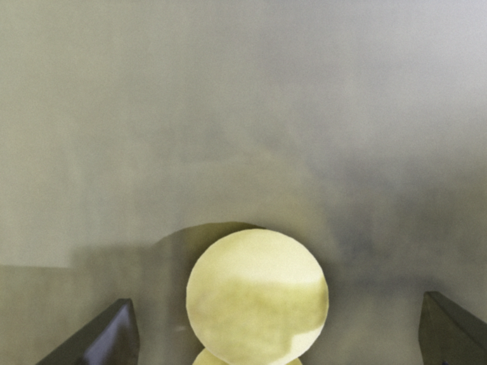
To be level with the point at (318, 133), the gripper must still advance 0.7 inches.
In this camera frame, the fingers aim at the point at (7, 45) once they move up.
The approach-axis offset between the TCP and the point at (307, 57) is 0.7 inches.
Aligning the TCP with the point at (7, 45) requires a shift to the left.
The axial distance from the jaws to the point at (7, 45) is 0.6 inches.
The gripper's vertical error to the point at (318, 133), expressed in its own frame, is 1.5 inches up.
